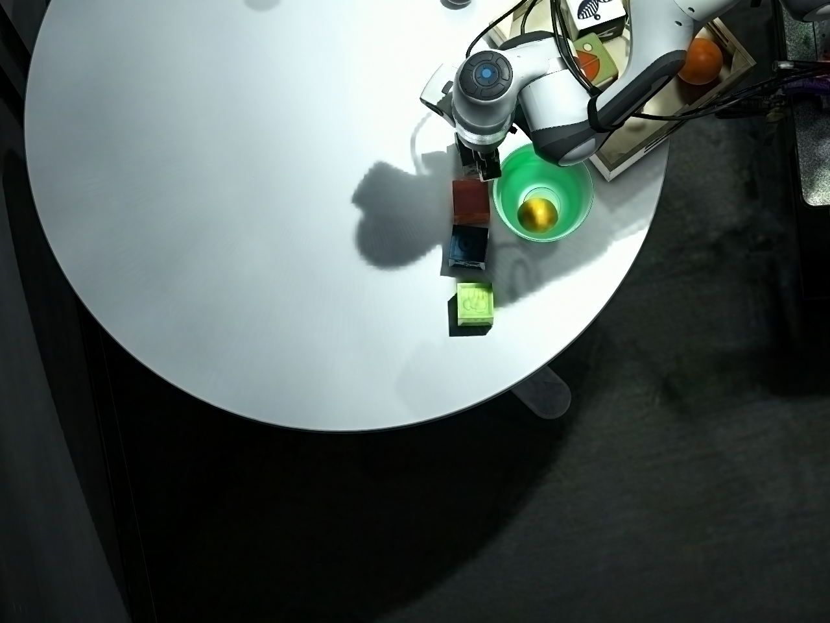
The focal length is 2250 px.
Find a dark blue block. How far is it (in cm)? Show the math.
Pixel: (471, 249)
Edge pixels: (450, 245), (486, 249)
Size in the image = √((486 - 450)² + (249 - 245)²) = 36 px
Real size ≈ 5.4 cm
Depth = focal length · real size / size in the image = 2250 · 5.4 / 36 = 337.5 cm
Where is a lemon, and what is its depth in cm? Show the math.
Pixel: (543, 221)
Edge pixels: (524, 201), (551, 228)
Size in the image = √((551 - 524)² + (228 - 201)²) = 38 px
Real size ≈ 5.8 cm
Depth = focal length · real size / size in the image = 2250 · 5.8 / 38 = 343.4 cm
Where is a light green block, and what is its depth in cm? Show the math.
Pixel: (469, 299)
Edge pixels: (457, 304), (493, 303)
Size in the image = √((493 - 457)² + (304 - 303)²) = 36 px
Real size ≈ 5.4 cm
Depth = focal length · real size / size in the image = 2250 · 5.4 / 36 = 337.5 cm
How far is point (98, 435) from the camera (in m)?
4.061
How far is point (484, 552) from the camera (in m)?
4.053
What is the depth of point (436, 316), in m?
3.398
